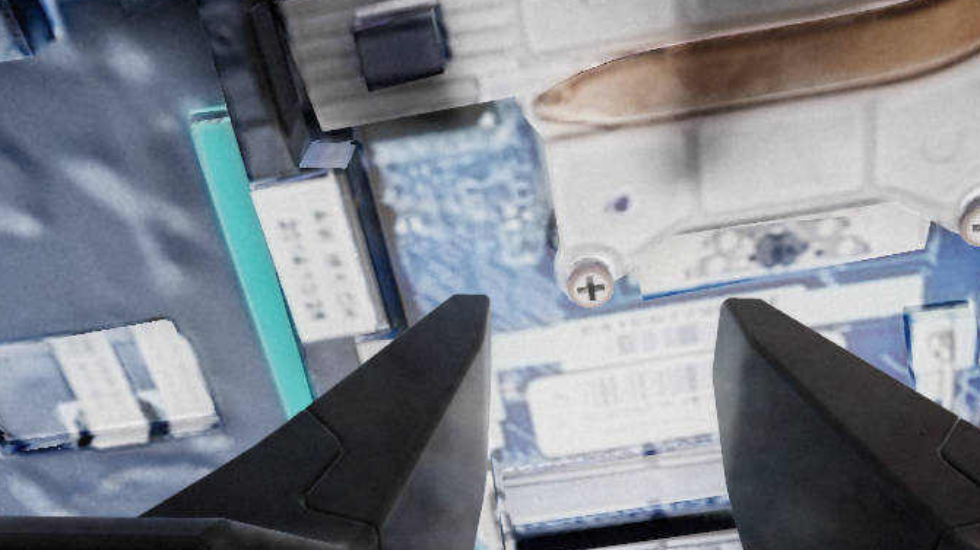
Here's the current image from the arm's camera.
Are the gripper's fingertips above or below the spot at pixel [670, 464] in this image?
Above.

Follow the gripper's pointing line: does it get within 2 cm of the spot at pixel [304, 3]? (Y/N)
N.

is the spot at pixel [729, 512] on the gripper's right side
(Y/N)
Y.

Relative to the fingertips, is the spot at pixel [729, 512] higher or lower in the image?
Lower.

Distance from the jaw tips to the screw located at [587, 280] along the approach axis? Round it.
Approximately 2 cm.

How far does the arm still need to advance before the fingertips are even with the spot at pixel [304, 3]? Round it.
Approximately 2 cm.

